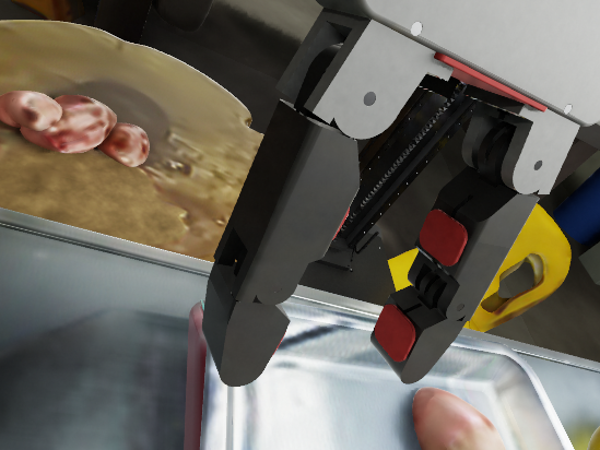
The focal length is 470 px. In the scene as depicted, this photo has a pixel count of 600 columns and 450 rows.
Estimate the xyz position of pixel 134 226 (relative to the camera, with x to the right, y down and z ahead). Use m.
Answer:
(-0.224, 0.002, 0.642)

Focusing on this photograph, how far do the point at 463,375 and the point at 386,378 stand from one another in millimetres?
99

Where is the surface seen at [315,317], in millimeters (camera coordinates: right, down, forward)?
(13, 77, 396)

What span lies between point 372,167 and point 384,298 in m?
0.44

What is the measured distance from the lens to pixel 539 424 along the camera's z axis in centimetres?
46.4

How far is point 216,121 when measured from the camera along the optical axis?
0.91m

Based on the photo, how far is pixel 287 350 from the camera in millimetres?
394

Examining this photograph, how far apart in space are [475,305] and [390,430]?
16.3 centimetres

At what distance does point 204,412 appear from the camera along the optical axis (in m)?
0.29

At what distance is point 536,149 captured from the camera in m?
0.25

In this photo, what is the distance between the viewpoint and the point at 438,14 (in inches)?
7.44

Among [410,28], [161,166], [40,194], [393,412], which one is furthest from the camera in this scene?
[161,166]

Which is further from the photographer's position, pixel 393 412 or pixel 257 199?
pixel 393 412

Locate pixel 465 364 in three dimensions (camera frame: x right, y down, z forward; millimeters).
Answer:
(167, 141, 480)

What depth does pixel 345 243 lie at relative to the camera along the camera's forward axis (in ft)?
4.65

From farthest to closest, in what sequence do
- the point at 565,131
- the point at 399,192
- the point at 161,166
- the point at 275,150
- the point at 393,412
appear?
1. the point at 399,192
2. the point at 161,166
3. the point at 393,412
4. the point at 565,131
5. the point at 275,150

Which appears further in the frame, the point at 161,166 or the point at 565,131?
the point at 161,166

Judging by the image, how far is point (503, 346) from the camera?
19.79 inches

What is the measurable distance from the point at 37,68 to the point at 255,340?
2.386 ft

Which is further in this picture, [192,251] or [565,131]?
[192,251]

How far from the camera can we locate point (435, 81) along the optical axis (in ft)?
0.84

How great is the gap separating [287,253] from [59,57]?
0.77 metres

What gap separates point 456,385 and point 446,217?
0.27m
